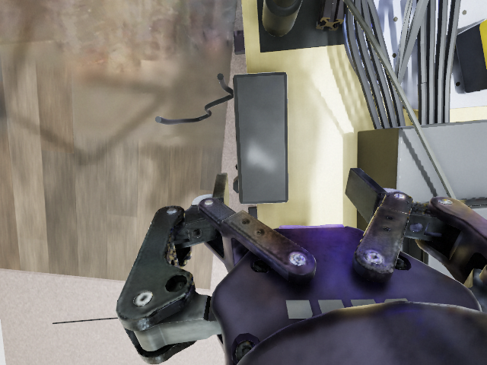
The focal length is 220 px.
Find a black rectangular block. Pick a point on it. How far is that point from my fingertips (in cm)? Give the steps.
Where the fingertips would meet: at (283, 177), depth ~ 17.1 cm
Black rectangular block: at (265, 169), depth ~ 27.2 cm
Forward = object depth - fingertip depth = 27.2 - 17.1 = 10.1 cm
Right of the fingertips ~ -0.4 cm
Down from the fingertips ~ -1.3 cm
Distance = sqrt(forward**2 + right**2 + down**2) = sqrt(10.1**2 + (-0.4)**2 + (-1.3)**2) = 10.2 cm
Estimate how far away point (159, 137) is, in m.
1.021
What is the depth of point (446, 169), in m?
0.219
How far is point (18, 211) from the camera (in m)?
1.093
